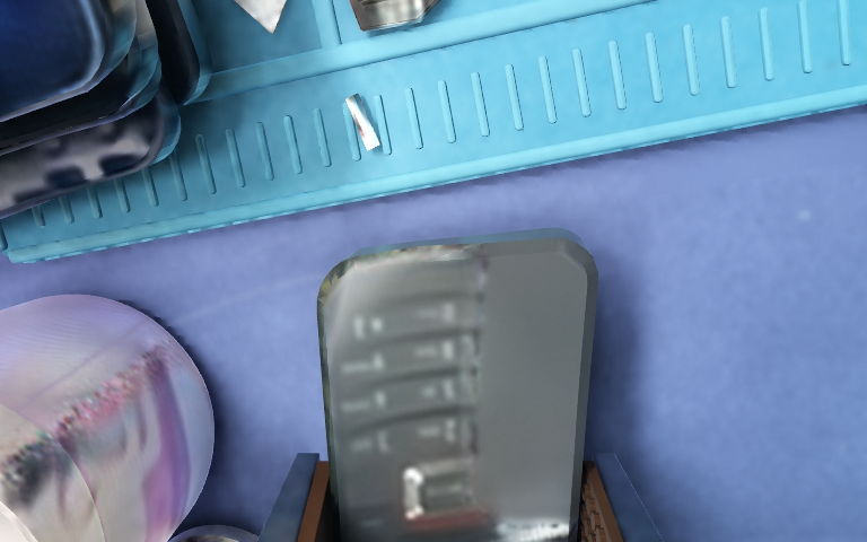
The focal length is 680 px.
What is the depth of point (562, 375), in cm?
12.0
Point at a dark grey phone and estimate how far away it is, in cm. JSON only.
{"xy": [419, 341], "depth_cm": 12.0}
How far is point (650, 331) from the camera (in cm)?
15.4
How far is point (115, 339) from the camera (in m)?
0.146
